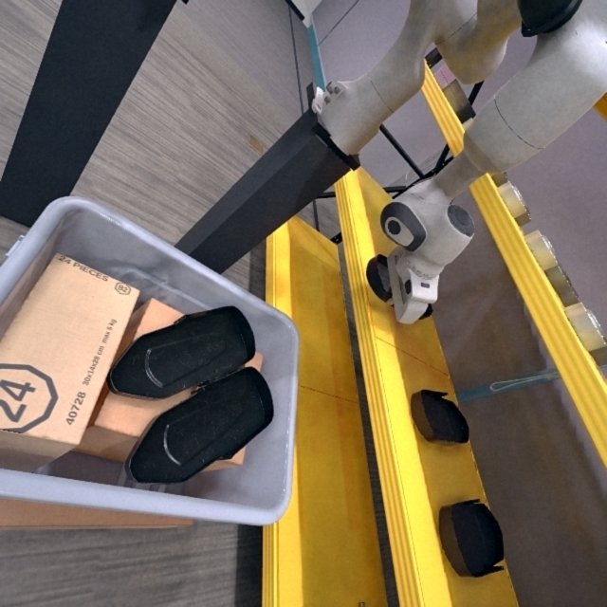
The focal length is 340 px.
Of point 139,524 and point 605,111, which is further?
point 605,111

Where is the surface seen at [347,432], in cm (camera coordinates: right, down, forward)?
(17.4, 50.8, 134.4)

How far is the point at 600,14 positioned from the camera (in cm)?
41.3

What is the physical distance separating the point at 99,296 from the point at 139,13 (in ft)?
1.688

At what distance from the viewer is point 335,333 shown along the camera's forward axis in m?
1.580

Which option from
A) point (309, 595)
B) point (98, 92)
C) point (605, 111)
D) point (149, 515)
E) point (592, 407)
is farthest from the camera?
point (605, 111)

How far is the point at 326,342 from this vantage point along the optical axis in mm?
1498

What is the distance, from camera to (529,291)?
0.699m

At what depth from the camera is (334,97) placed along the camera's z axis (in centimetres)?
83.5

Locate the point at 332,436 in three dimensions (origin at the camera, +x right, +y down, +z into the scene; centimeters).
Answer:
(10.8, 49.7, 126.9)

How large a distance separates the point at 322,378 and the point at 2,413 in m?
1.055

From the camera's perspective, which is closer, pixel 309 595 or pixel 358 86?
pixel 358 86

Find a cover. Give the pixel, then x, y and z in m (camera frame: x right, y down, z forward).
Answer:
[484, 546], at (0.465, 0.626, 0.876)

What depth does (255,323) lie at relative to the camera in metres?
0.866

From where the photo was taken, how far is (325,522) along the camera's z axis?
107.9 centimetres

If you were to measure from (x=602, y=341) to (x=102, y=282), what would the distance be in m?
0.936

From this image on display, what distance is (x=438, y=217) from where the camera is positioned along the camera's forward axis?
651mm

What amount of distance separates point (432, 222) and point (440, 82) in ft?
2.657
